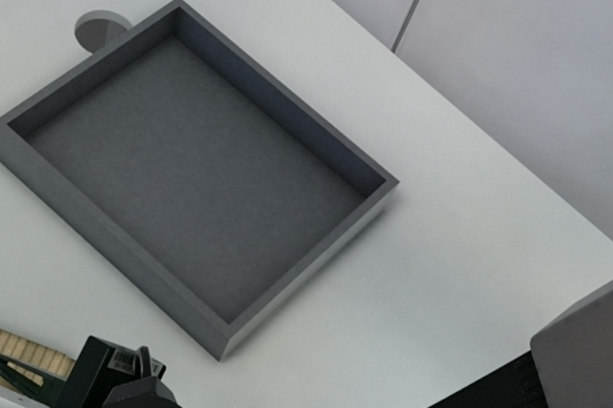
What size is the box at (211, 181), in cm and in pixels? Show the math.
Real size ≈ 25.2 cm
Endpoints: (80, 62), (312, 274)
Size in pixels = √((312 - 80)² + (274 - 62)²) = 314 px
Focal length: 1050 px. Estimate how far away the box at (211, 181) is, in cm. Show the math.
Depth = focal length · real size / size in pixels = 1050 · 25.2 / 314 = 84.3 cm
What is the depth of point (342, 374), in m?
0.79
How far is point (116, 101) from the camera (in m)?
0.86
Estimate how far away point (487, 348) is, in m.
0.83
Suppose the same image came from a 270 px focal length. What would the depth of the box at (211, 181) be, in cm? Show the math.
Depth = focal length · real size / size in pixels = 270 · 25.2 / 314 = 21.7 cm
